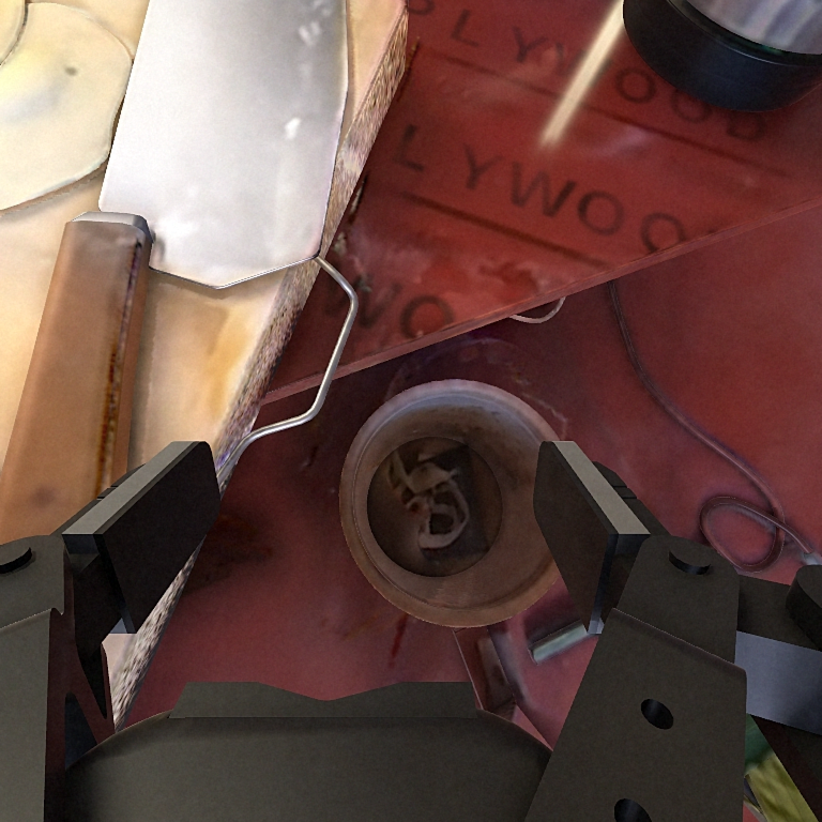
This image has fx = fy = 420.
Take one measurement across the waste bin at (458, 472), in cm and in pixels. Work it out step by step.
Physical span ≈ 21.1 cm
Edge pixels: (448, 379), (450, 626)
Span in pixels = √((450 − 448)² + (626 − 379)²) = 247 px
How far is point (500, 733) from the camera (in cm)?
4.0
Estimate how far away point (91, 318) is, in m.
0.142
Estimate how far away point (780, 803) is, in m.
0.264
